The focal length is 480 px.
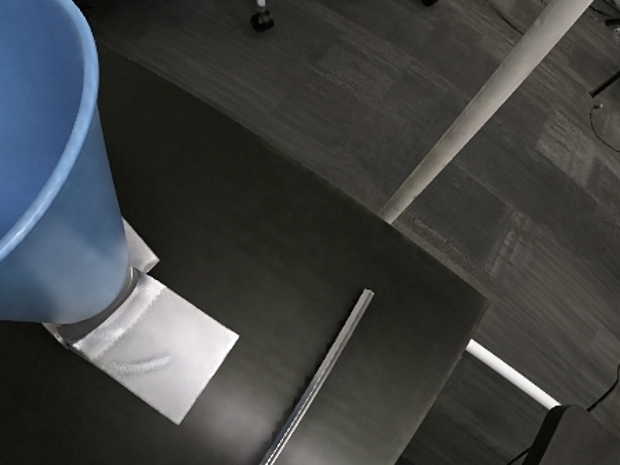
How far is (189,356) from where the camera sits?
0.200m

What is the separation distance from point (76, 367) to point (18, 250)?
133 mm

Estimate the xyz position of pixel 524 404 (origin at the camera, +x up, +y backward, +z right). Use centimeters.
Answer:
(-46.4, -122.6, 62.1)

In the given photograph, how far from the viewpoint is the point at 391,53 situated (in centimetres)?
151.3

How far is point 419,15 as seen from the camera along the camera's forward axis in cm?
159.8

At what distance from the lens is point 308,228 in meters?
0.229

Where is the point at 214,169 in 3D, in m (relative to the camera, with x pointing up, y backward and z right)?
(0.031, -0.230, -0.045)

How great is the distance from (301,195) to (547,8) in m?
0.404

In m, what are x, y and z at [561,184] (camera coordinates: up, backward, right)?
(0.176, -1.479, 0.843)

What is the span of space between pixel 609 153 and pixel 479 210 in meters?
0.697

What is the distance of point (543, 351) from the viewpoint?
1286mm

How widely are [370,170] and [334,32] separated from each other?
506mm

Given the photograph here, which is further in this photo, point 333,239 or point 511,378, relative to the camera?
point 511,378

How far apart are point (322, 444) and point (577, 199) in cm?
157.8

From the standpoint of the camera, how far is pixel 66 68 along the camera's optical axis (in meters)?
0.115

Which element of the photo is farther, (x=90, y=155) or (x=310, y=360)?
(x=310, y=360)

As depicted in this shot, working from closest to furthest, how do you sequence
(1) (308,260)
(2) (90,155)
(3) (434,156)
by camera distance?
(2) (90,155), (1) (308,260), (3) (434,156)

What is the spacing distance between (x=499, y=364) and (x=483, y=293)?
0.672 ft

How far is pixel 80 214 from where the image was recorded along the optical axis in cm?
10.2

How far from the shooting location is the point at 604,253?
1.435 metres

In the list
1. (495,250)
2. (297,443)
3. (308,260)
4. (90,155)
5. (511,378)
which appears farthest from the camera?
(495,250)

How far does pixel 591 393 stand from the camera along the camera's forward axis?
4.187ft

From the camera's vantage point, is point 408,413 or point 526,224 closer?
point 408,413
